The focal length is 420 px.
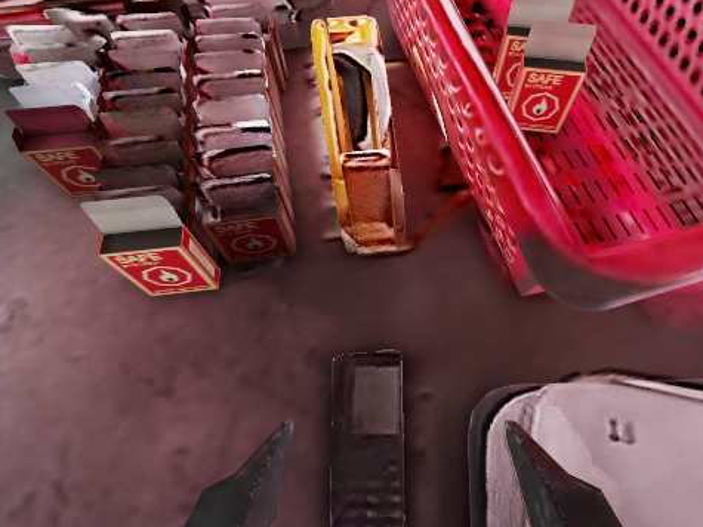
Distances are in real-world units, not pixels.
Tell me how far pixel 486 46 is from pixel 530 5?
0.118 m

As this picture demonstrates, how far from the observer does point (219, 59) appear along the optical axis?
1.292 feet

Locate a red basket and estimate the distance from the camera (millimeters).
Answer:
(472, 132), 225 millimeters

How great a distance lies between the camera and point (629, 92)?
1.473 feet

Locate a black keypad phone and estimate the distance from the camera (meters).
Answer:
(379,376), 0.321 meters

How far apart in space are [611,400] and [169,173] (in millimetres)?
368

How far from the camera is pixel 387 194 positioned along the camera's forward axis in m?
0.317

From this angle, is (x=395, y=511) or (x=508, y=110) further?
(x=395, y=511)

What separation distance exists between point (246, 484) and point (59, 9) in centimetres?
51.6

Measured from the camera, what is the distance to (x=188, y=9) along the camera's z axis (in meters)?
0.448

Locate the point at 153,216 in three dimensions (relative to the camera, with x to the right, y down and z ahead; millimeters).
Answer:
(-140, -34, 315)

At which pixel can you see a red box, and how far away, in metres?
(555, 62), 0.374 metres

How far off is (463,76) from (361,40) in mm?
149

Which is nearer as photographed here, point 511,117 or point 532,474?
point 532,474

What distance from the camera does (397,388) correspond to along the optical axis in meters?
0.315

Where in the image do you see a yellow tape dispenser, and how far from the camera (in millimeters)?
(366, 181), 305 millimeters

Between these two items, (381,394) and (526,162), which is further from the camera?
(381,394)

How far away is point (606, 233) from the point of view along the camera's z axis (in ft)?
1.217

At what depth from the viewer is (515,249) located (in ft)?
1.007

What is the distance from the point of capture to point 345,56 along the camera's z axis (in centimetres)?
33.8

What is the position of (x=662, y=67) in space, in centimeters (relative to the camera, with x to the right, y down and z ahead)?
(36.5, -23.0, 45.3)
